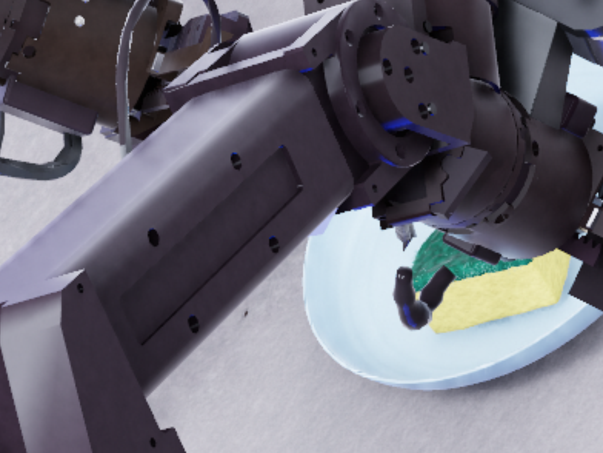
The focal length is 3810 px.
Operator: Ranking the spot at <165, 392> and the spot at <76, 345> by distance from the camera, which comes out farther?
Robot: the spot at <165, 392>
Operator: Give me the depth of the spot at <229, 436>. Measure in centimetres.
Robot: 166 centimeters
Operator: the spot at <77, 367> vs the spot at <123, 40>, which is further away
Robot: the spot at <123, 40>
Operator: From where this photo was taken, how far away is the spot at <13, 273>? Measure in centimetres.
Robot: 116 centimeters
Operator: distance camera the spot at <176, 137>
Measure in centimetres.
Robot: 124 centimeters
